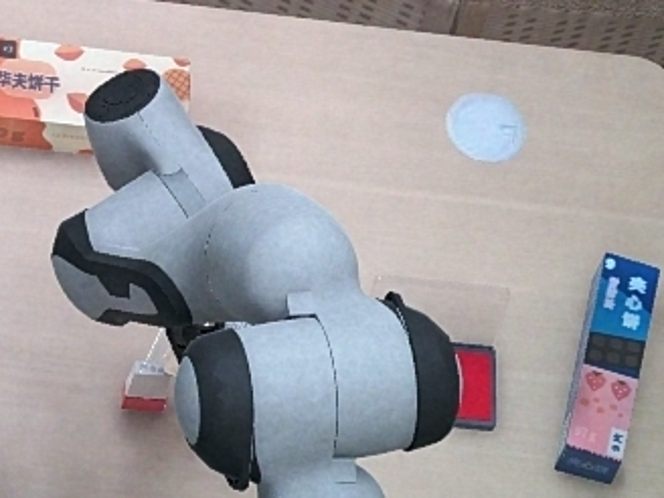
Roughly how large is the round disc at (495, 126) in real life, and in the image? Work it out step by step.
True span: about 7.8 cm
Edge pixels: (445, 126), (525, 126)
Span in pixels = 525 - 445 = 80 px
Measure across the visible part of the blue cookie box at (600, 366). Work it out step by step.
True span: about 6.0 cm
Edge pixels: (575, 361), (639, 374)
Span in pixels = sqrt((639 - 575)^2 + (374 - 361)^2) = 65 px
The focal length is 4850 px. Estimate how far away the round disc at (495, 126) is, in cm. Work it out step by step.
Distance from the camera = focal length * true span / span in pixels = 4850 * 7.8 / 80 = 472.9 cm
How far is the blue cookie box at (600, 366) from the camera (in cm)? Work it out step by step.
Distance from the camera = focal length * true span / span in pixels = 4850 * 6.0 / 65 = 447.7 cm
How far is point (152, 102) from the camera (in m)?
4.042
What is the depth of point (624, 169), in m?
4.598
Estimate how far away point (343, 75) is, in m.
4.613
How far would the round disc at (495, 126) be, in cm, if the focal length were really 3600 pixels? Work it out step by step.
Distance from the camera = focal length * true span / span in pixels = 3600 * 7.8 / 80 = 351.0 cm
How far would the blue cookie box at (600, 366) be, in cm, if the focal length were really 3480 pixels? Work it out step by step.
Distance from the camera = focal length * true span / span in pixels = 3480 * 6.0 / 65 = 321.2 cm
